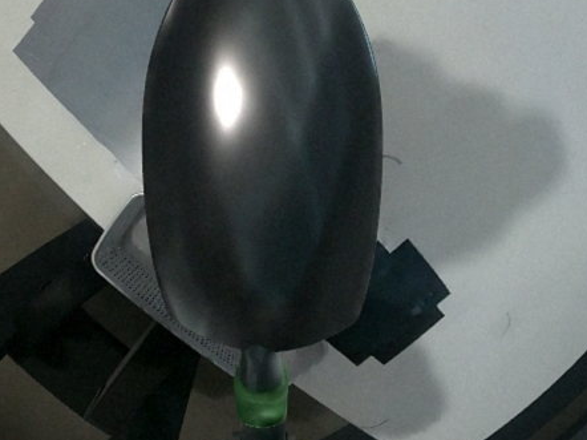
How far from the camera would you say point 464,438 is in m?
0.473

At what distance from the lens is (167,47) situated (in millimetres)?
74

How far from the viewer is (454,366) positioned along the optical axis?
1.353ft

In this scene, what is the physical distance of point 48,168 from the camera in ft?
0.989

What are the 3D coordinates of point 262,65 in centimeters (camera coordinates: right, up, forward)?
(-0.7, 3.7, 7.3)

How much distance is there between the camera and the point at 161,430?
0.684 m

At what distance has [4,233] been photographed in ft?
3.441

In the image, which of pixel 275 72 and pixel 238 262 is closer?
pixel 275 72

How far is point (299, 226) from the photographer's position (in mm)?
90

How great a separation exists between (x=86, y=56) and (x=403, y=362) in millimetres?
530

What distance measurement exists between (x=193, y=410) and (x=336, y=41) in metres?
1.661

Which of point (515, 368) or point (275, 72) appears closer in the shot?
point (275, 72)

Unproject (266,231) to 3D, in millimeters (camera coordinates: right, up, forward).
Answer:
(-7, -3, 91)

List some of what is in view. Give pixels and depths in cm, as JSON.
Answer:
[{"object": "garden trowel", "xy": [256, 61], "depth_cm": 7.2}]

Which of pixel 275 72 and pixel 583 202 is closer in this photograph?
pixel 275 72

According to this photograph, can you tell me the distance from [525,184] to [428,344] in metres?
0.244

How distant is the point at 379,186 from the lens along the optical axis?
9.5cm

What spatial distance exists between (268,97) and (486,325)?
45.7 centimetres
